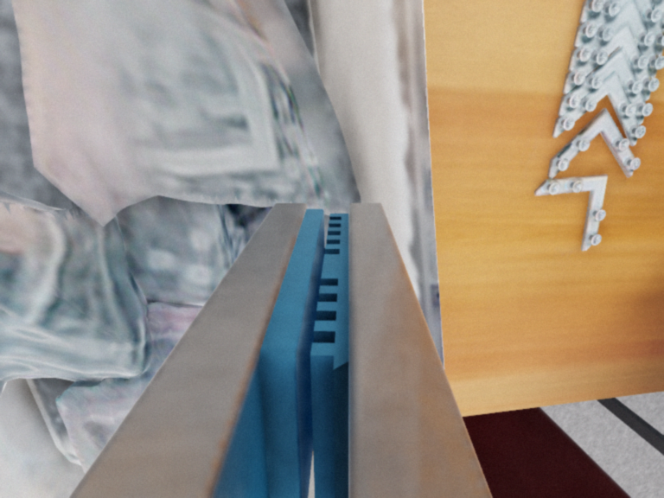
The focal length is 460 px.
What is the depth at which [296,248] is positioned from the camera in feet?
0.20

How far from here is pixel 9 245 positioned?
4.55 inches

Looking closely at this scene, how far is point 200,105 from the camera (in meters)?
0.14

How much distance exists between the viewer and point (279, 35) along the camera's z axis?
154 millimetres

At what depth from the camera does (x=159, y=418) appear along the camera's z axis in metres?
0.03

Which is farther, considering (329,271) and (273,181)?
(273,181)

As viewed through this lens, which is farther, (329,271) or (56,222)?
(56,222)

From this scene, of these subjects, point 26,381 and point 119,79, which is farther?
point 26,381

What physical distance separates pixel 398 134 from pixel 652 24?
0.585 feet

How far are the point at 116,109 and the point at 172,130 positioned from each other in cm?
1.6

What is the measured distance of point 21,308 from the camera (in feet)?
0.41

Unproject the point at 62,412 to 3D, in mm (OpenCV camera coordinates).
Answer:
(-87, 53, 149)

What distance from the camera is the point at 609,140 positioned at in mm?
237

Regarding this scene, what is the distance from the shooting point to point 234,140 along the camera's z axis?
0.15m

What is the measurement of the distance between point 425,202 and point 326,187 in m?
0.04

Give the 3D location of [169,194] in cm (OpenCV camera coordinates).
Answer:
(-4.9, -1.6, 13.8)

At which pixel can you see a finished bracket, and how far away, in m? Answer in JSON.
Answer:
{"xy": [618, 98], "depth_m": 0.231}

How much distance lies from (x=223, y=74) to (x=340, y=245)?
0.11 meters
